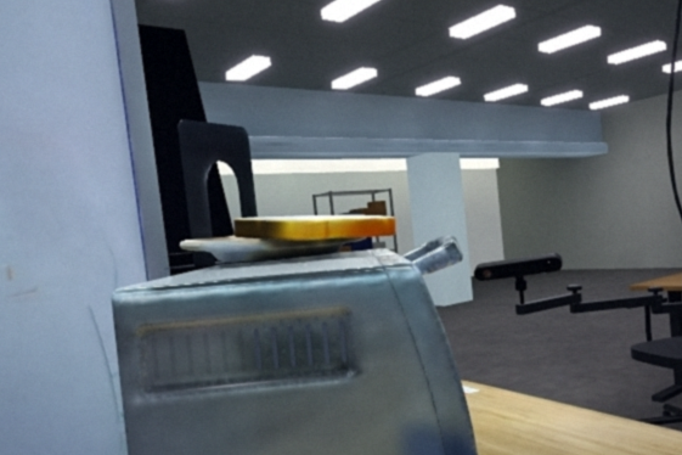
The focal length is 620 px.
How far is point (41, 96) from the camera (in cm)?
119.6
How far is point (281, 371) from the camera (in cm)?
40.5
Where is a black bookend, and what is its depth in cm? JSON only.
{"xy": [215, 141], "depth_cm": 68.7}
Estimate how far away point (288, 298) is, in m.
0.400
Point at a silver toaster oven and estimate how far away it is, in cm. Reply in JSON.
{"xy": [349, 426], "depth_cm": 40.6}
